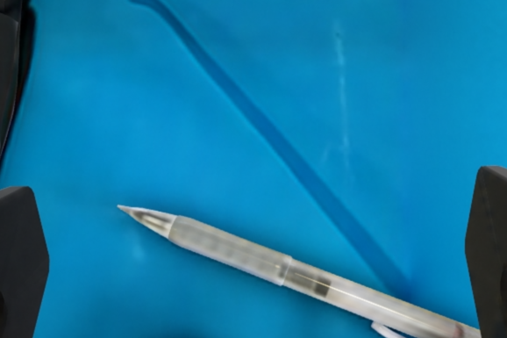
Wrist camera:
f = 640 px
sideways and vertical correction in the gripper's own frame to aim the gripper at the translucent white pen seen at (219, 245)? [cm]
2 cm left, 8 cm down
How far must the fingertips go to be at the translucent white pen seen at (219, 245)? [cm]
12 cm
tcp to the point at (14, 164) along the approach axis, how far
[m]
0.12 m
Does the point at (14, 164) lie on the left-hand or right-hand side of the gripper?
left
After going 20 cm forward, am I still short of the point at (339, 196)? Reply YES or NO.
NO
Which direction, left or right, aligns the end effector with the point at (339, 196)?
right
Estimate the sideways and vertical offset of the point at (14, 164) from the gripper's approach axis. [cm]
9 cm left, 6 cm down
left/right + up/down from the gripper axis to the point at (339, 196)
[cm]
2 cm right, 7 cm down
